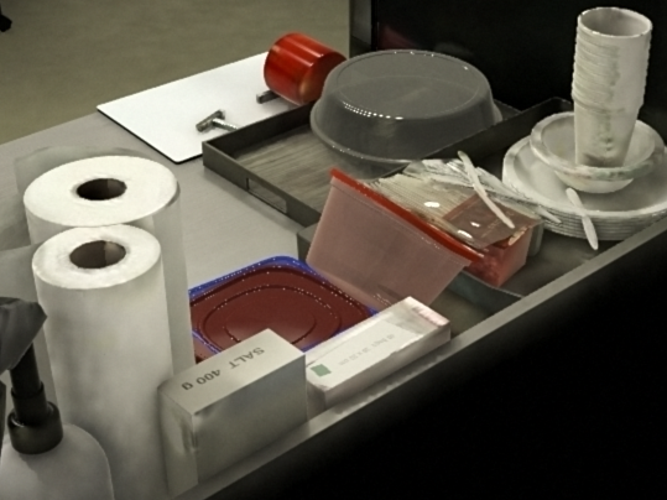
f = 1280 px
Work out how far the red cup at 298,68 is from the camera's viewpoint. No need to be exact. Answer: 177 cm
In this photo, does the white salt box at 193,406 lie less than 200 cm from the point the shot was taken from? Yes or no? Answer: yes
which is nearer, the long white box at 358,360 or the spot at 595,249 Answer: the long white box at 358,360
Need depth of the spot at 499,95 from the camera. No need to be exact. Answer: 178 cm
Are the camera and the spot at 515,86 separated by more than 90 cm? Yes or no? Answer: yes
